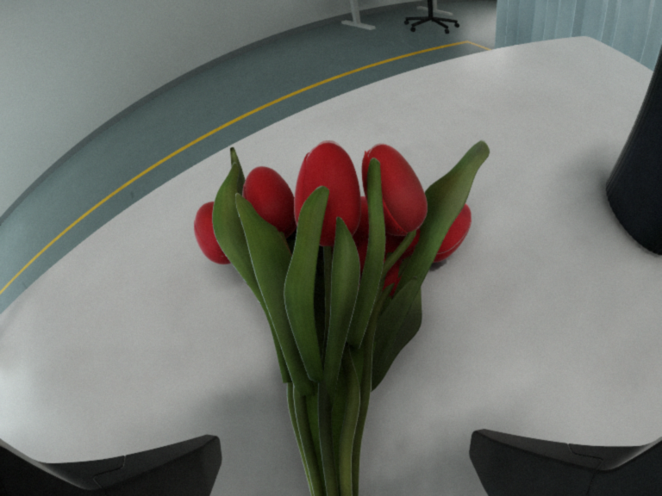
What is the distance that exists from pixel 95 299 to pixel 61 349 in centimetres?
6.3

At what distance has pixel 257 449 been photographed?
0.434 feet

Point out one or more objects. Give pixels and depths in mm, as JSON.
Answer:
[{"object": "red flowers", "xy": [329, 275], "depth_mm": 135}]

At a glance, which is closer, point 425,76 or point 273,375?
point 273,375

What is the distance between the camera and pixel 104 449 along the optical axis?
13.5cm

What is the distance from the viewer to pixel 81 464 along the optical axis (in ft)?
0.114

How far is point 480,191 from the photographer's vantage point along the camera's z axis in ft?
0.668

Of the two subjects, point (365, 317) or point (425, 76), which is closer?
point (365, 317)

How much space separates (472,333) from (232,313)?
14.5 cm

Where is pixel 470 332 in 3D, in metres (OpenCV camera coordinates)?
(0.076, 0.047, 0.149)

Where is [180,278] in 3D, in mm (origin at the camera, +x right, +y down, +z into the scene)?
(-114, 23, 208)

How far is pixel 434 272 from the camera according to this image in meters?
0.174

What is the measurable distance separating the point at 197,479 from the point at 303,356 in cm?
6.3

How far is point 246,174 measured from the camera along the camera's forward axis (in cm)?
26.4

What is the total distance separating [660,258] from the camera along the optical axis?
135mm

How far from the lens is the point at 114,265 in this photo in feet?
0.764

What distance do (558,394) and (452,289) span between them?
9.0 cm
